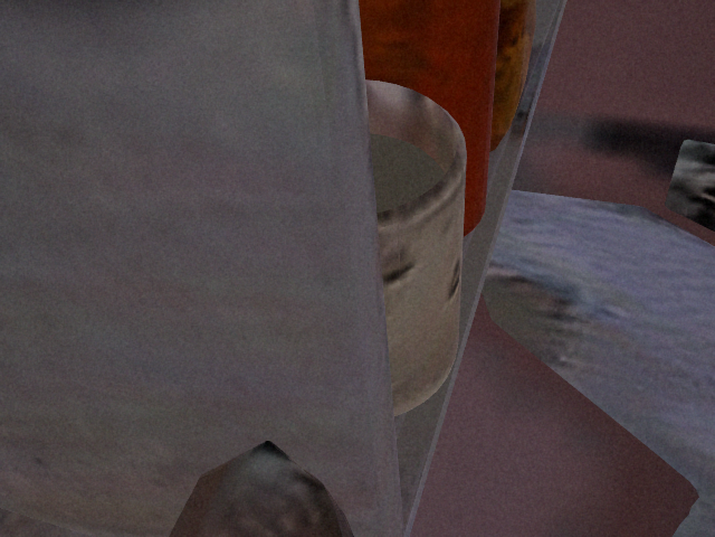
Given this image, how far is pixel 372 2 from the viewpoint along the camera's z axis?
0.311 metres

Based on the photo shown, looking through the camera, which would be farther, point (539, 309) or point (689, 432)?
point (539, 309)

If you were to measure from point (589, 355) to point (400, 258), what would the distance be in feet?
0.643

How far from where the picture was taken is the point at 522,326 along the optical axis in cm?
45.3

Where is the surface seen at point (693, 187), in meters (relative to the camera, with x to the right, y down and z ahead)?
(0.197, -0.047, 0.508)

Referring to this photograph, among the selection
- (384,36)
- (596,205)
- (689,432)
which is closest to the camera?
(384,36)

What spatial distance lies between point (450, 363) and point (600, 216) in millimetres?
203

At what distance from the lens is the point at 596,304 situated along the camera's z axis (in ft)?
1.500

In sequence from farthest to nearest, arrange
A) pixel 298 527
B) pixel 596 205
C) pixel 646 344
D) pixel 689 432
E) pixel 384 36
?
pixel 596 205, pixel 646 344, pixel 689 432, pixel 384 36, pixel 298 527

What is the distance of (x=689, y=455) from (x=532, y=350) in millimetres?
90

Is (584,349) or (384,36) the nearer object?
(384,36)

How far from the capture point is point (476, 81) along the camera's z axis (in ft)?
1.125

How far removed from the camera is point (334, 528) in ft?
0.565

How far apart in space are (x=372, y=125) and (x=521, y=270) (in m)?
0.186

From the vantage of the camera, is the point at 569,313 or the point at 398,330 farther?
the point at 569,313

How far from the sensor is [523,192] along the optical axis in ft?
1.728

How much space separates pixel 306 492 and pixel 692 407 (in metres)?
0.292

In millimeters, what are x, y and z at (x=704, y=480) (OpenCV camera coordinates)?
(154, 94, 384)

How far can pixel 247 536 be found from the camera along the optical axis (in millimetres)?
161

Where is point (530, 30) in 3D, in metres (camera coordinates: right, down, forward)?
(0.084, -0.116, 0.422)

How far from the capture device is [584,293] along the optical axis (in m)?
0.463

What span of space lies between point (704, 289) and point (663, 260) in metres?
0.028

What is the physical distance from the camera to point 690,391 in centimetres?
41.5
